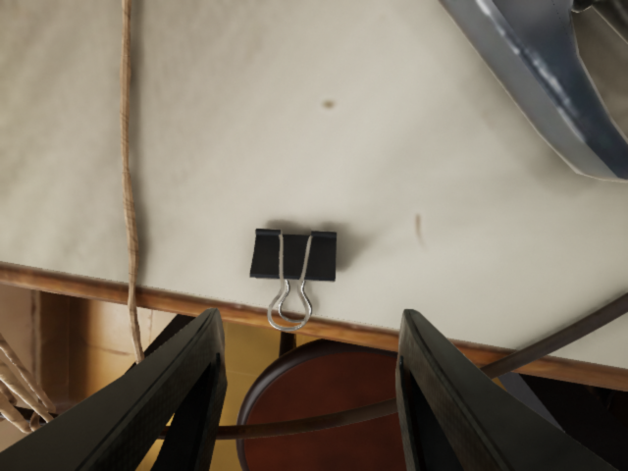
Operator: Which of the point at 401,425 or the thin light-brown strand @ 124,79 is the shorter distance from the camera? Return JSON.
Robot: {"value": "point at 401,425"}
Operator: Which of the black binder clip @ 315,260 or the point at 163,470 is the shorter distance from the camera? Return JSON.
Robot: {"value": "point at 163,470"}
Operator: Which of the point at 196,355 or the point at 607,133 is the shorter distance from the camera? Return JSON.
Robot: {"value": "point at 196,355"}
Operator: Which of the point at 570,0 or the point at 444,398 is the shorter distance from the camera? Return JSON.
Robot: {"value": "point at 444,398"}
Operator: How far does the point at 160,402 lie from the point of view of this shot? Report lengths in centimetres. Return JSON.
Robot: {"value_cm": 6.4}
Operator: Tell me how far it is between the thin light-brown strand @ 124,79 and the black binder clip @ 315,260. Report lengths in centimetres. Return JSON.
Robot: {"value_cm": 9.6}
